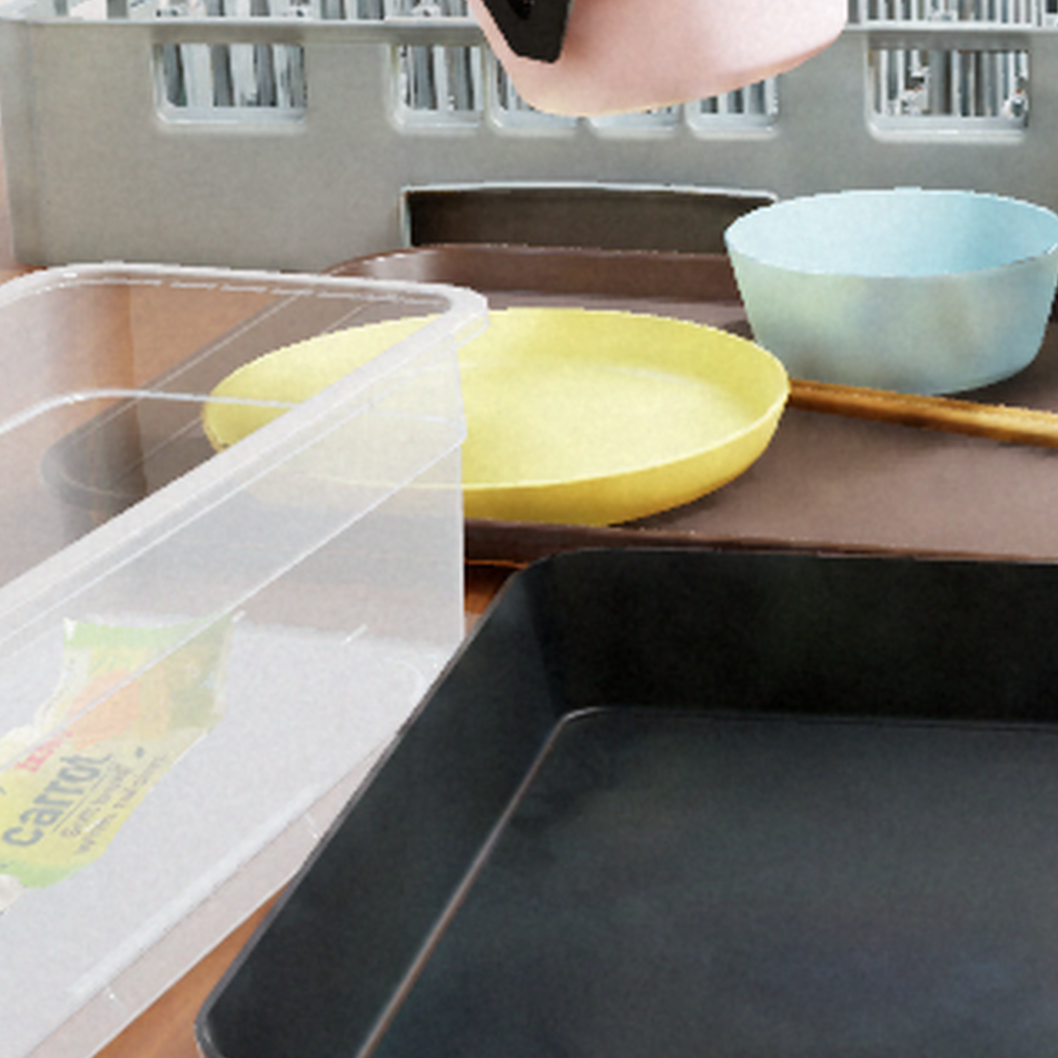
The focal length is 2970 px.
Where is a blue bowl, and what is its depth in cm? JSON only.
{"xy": [996, 272], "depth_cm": 98.3}
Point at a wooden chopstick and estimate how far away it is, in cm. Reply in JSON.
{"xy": [949, 418], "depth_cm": 96.7}
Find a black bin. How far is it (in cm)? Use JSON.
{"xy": [552, 916], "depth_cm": 66.4}
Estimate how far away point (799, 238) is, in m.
1.071
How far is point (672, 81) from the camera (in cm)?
82.8
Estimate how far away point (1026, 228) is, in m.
1.061
